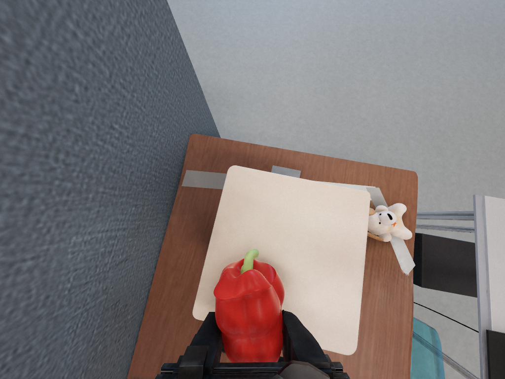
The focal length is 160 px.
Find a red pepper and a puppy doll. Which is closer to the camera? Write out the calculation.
Red pepper: at (257, 306), depth ≈ 9.6 cm
Puppy doll: at (394, 224), depth ≈ 23.4 cm
Compare the depths: 9.6 < 23.4
Answer: red pepper
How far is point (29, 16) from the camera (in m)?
0.086
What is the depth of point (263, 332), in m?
0.098
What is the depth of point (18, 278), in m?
0.100
